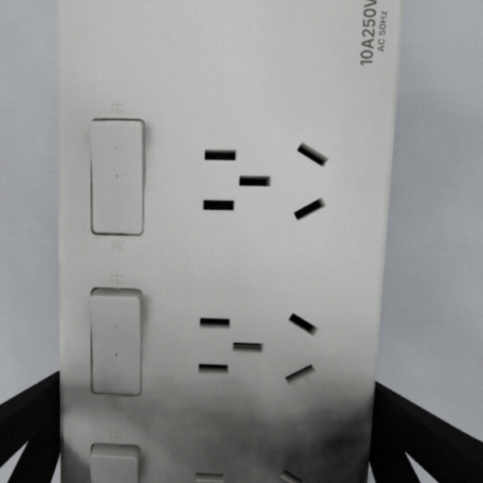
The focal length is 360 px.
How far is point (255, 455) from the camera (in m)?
0.100
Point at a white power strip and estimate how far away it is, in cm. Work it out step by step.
Position in the image: (201, 439)
Opposite edges: (59, 272), (383, 272)
Apparent span = 383 - 59 = 324 px
Physical span: about 8.6 cm
Distance from the camera = focal length * physical span / apparent span = 360 * 8.6 / 324 = 9.6 cm
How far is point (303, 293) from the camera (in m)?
0.095
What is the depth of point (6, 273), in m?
0.211
